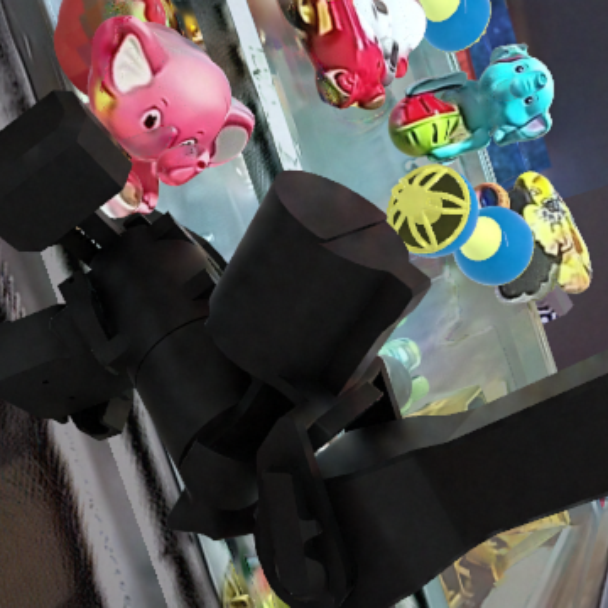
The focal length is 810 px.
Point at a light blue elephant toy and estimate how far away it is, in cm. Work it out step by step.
Position in the image: (463, 122)
Edges: (388, 130), (553, 82)
Apparent size = √((553 - 388)² + (130 - 82)²) = 172 px
True size ≈ 12.0 cm
Distance from the camera = focal length · true size / apparent size = 810 · 12.0 / 172 = 56.5 cm
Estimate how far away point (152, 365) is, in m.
0.327
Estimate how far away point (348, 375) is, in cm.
29.3
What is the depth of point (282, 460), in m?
0.280
